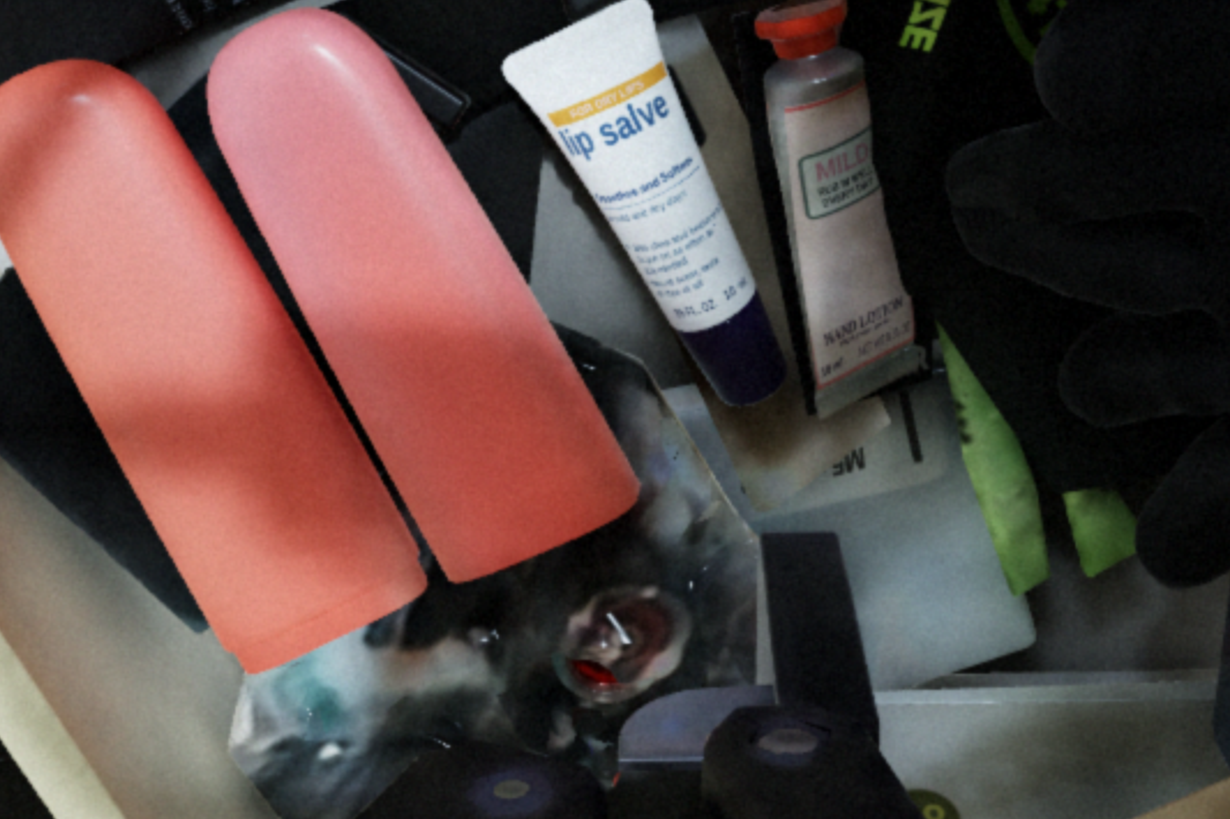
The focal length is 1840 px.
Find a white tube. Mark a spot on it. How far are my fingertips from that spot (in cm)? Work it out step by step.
Where the fingertips would meet: at (1028, 627), depth ≈ 17.2 cm
White tube: at (594, 107), depth ≈ 33.5 cm
Forward = object depth - fingertip depth = 33.5 - 17.2 = 16.3 cm
Right of the fingertips ≈ -6.0 cm
Down from the fingertips ≈ -8.4 cm
Straight-line distance = √(forward² + right² + down²) = √(16.3² + (-6.0)² + (-8.4)²) = 19.3 cm
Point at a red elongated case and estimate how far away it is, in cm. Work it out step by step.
Pixel: (114, 204)
Edges: (28, 71), (341, 636)
Apparent size = √((341 - 28)² + (636 - 71)²) = 646 px
True size ≈ 11.8 cm
Depth = focal length · true size / apparent size = 1840 · 11.8 / 646 = 33.6 cm
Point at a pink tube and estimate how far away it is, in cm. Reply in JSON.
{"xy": [864, 280], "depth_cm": 37.0}
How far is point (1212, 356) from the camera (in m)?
0.335
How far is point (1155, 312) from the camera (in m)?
0.338
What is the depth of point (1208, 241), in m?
0.322
